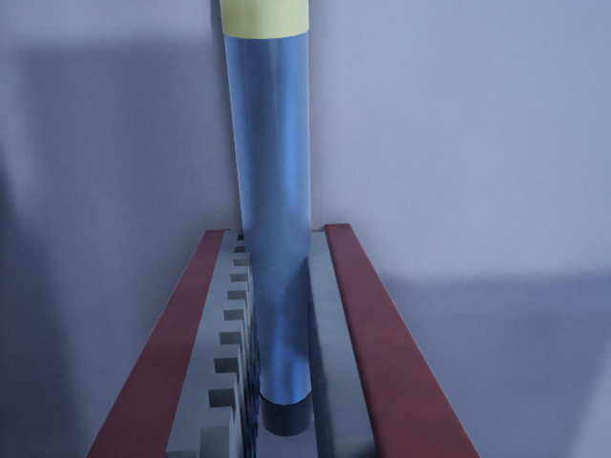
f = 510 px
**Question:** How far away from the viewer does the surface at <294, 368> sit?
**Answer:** 7.2cm

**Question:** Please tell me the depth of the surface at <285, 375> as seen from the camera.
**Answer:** 7.2cm

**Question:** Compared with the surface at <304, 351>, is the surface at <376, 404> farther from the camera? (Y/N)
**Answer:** N

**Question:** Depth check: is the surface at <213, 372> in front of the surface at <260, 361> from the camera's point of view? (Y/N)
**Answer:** Y

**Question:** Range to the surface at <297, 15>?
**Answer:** 4.8cm

